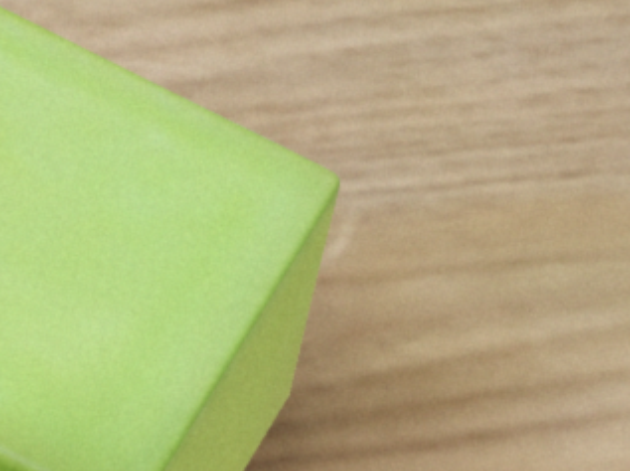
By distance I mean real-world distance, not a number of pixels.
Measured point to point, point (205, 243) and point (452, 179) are 135 millimetres apart.
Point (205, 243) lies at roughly 445 millimetres from the camera.
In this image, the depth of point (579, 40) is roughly 593 millimetres.
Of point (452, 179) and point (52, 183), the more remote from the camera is point (452, 179).
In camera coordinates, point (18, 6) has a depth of 582 millimetres.
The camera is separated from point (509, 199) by 574 millimetres.
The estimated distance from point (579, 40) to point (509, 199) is 33 millimetres.
